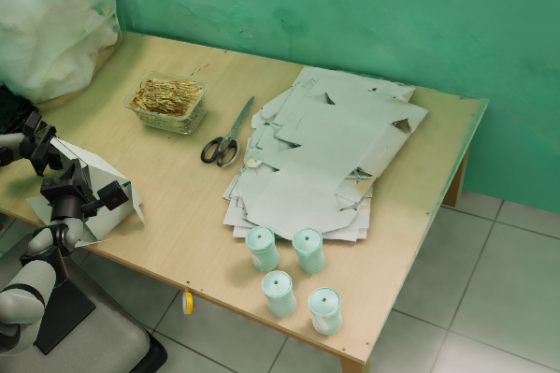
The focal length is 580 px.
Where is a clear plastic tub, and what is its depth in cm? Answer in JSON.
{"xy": [196, 108], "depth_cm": 128.1}
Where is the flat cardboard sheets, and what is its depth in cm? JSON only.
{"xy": [346, 139], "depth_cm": 115.9}
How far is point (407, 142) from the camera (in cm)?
114.6
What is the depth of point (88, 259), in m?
1.593
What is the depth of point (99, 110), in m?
1.433
